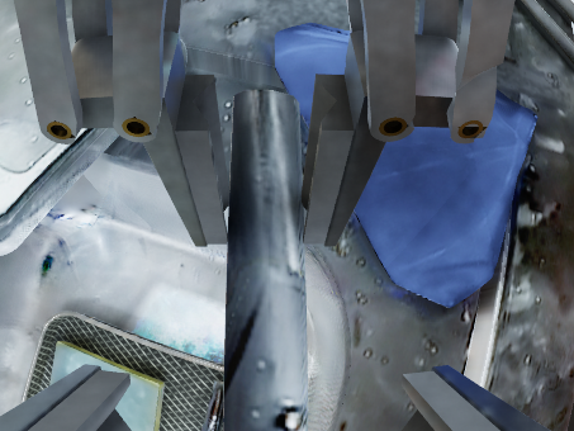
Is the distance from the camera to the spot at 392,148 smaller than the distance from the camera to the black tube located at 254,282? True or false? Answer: False
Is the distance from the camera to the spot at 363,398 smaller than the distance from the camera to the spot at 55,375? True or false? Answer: True
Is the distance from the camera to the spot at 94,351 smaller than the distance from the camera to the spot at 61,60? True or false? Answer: False
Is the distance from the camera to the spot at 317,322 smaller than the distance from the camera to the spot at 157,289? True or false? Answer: True
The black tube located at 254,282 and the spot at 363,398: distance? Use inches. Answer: Approximately 4.8 in
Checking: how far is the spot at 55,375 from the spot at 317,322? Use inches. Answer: Approximately 10.4 in
